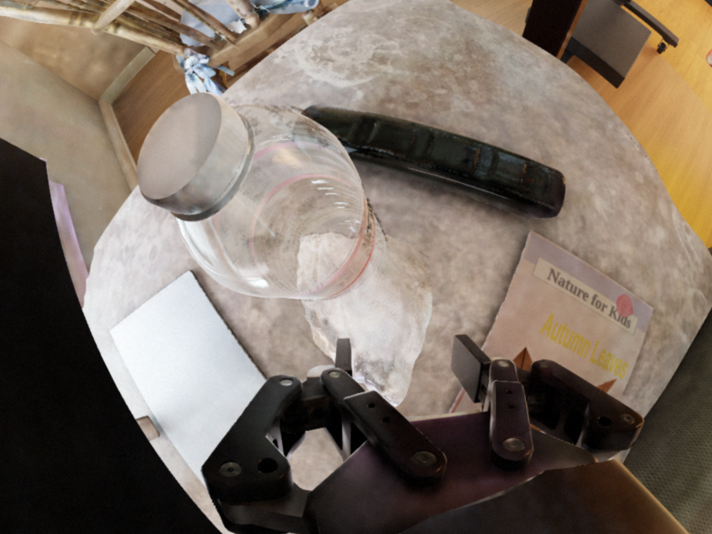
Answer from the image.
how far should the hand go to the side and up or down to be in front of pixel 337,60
3.8 centimetres left, 23.5 centimetres up

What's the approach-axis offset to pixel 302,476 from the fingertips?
4.2 centimetres

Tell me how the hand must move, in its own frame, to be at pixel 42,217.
31.3 centimetres left, 8.9 centimetres up, 4.8 centimetres forward

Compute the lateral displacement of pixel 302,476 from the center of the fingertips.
7.0 centimetres left

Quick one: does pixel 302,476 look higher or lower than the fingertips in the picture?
lower

